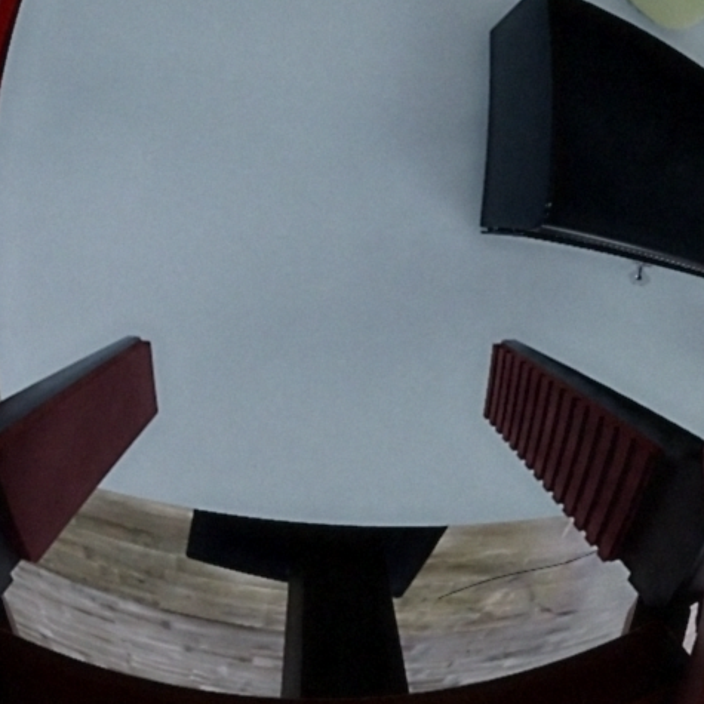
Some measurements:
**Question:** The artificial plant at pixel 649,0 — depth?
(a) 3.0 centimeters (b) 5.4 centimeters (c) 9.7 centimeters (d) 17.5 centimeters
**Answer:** (d)

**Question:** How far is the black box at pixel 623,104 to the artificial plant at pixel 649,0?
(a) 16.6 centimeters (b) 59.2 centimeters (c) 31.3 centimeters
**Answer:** (a)

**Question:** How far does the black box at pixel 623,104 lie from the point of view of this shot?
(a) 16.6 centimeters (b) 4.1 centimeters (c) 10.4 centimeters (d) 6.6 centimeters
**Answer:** (a)

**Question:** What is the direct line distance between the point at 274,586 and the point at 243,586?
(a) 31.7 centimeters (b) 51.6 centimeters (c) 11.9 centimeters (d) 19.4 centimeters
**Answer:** (c)

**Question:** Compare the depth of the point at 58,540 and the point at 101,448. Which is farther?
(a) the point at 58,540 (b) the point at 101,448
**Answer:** (a)

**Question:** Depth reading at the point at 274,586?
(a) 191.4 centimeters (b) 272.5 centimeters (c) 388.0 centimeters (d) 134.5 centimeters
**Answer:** (d)

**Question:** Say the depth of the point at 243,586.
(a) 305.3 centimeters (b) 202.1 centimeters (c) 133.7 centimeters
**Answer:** (c)

